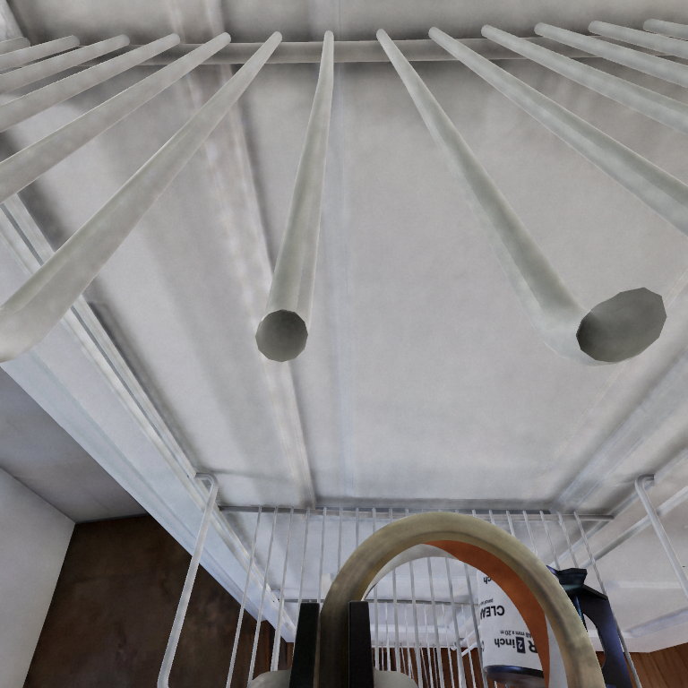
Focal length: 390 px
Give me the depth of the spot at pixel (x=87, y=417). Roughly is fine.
0.31 meters.
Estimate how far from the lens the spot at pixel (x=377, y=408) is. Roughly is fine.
0.23 meters.
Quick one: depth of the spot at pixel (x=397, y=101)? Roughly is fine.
0.12 meters.
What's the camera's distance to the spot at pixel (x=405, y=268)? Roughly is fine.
0.16 meters.
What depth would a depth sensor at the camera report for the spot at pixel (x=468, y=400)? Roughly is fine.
0.22 meters.
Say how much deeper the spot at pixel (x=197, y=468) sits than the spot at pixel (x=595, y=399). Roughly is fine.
0.06 meters.
